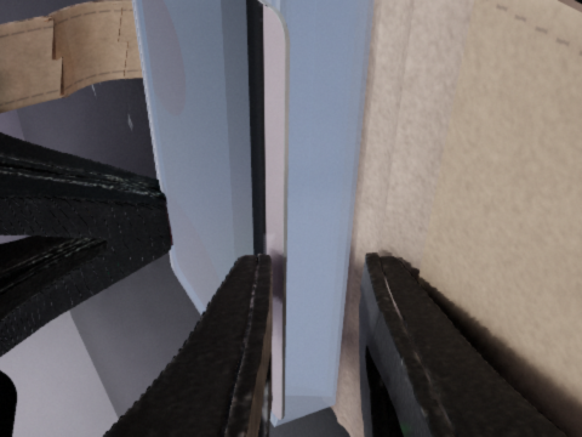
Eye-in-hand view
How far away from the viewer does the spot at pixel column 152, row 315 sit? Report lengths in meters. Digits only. 0.306
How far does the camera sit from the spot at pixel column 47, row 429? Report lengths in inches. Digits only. 24.2
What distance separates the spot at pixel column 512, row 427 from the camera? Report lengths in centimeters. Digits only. 6.3
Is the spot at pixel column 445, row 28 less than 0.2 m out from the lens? yes
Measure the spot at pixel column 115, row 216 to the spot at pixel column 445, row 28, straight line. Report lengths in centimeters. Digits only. 9.2
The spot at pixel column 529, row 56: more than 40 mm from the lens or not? yes
